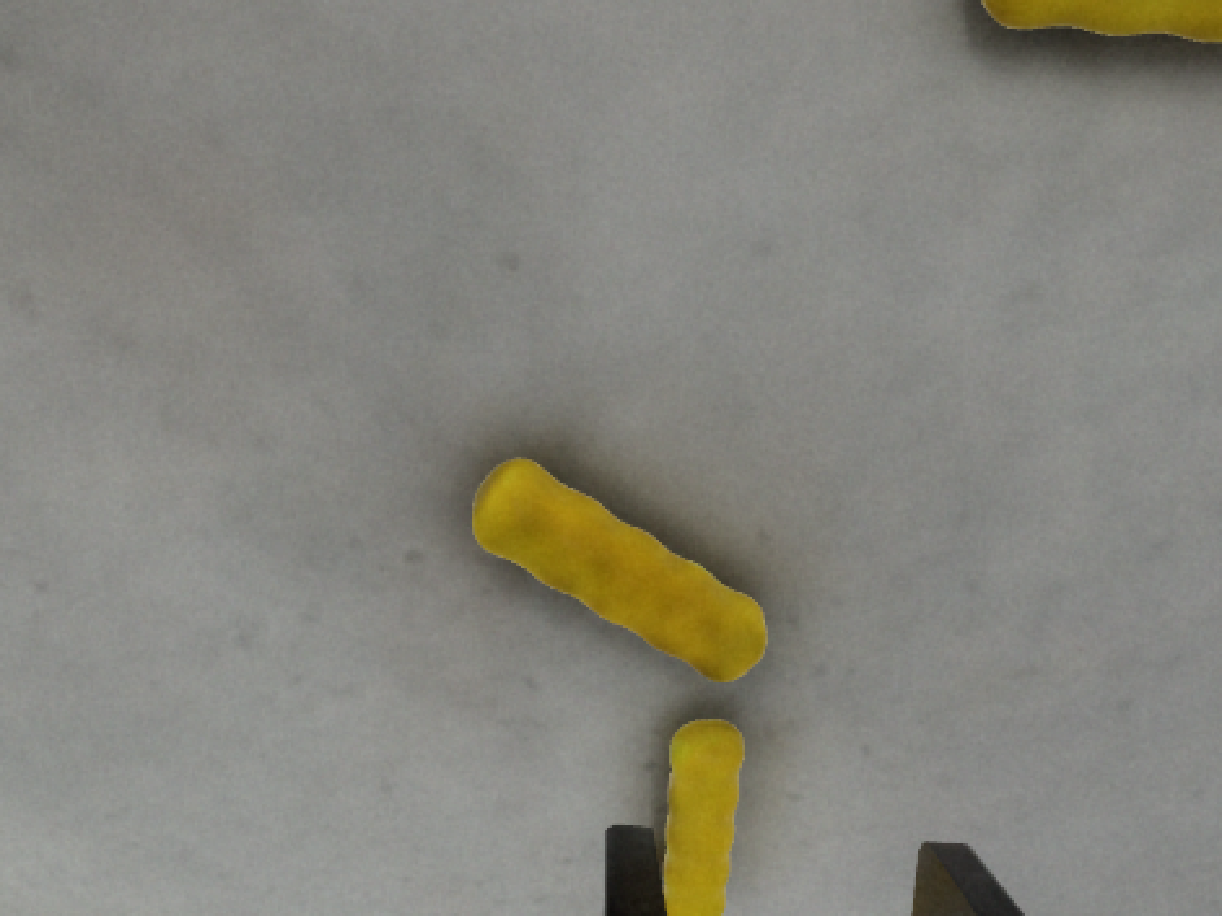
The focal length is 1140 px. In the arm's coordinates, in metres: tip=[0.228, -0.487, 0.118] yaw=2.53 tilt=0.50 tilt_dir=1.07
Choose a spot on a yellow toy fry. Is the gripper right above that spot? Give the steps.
Yellow toy fry: at (691, 844)
Going straight down, the gripper lands at: (735, 680)
Offset right in the image ≈ -0.006 m
Offset up in the image ≈ -0.031 m
Image right, in the arm's axes = (cos(yaw), sin(yaw)) = (cos(2.53), sin(2.53)) = (-0.819, 0.574)
Image up, in the arm's axes = (-sin(yaw), cos(yaw)) = (-0.574, -0.819)
Move = offset right × image right + offset up × image up = -0.006 × (-0.819, 0.574) + (-0.031) × (-0.574, -0.819) = (0.023, 0.022) m
Goal = tip + move = (0.228, -0.487) + (0.023, 0.022) = (0.251, -0.465) m
Distance to move = √(0.023² + 0.022²) = 0.032 m
Lined up (within 0.02 m)? 0.032 ≥ 0.02, so no
